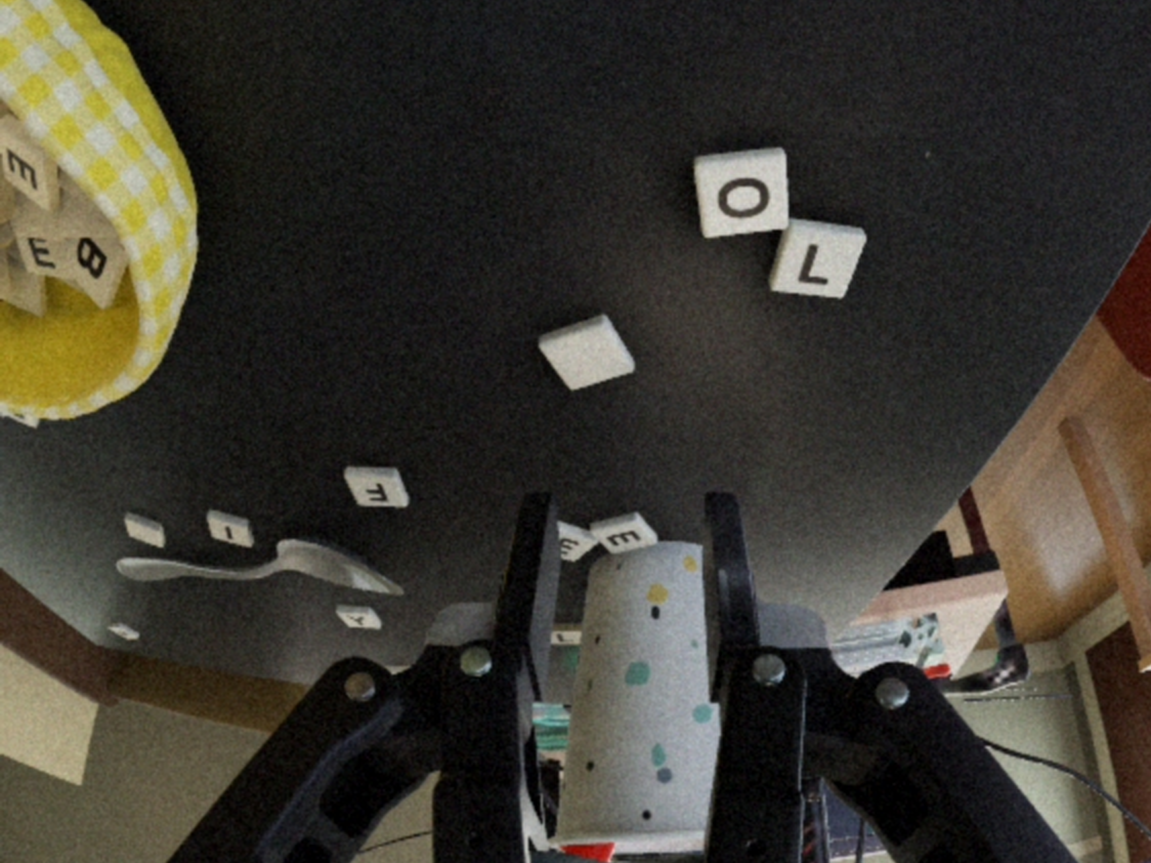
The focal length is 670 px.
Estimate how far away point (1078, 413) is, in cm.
161.9
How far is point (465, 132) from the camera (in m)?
0.122
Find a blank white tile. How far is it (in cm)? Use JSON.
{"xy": [607, 359], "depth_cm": 16.8}
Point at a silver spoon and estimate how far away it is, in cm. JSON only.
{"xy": [320, 554], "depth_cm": 25.2}
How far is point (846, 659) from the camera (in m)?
0.516
